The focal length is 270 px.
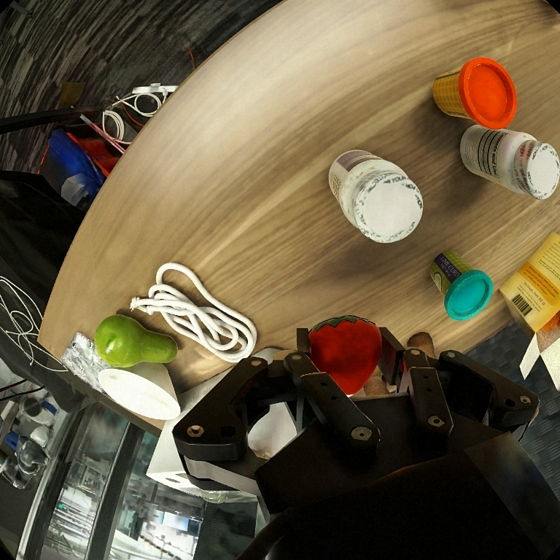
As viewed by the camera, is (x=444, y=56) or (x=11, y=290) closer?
(x=444, y=56)

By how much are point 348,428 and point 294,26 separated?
0.237 m

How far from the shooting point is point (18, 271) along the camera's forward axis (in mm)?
405

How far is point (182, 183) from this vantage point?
0.672 ft

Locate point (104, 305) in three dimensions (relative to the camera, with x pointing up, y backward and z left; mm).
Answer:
(-33, -288, 224)

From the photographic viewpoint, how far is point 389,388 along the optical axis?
1.156 ft

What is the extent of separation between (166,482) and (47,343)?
33.3 centimetres

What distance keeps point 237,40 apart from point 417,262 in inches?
9.87

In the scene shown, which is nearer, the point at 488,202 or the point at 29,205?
the point at 488,202

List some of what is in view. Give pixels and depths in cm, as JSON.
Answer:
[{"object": "white oval dish", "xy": [152, 397], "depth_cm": 34.7}, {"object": "green fruit", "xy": [119, 338], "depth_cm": 25.0}]

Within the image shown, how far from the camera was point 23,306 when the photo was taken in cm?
45.8

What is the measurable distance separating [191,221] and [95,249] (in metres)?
0.128

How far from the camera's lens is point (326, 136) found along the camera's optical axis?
0.181m

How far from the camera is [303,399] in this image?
3.61 inches

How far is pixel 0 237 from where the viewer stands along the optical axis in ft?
1.220

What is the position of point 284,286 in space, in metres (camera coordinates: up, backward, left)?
(-0.006, -0.258, -0.005)

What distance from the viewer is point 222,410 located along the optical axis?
3.12 inches

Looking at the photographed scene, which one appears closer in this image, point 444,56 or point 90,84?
point 444,56
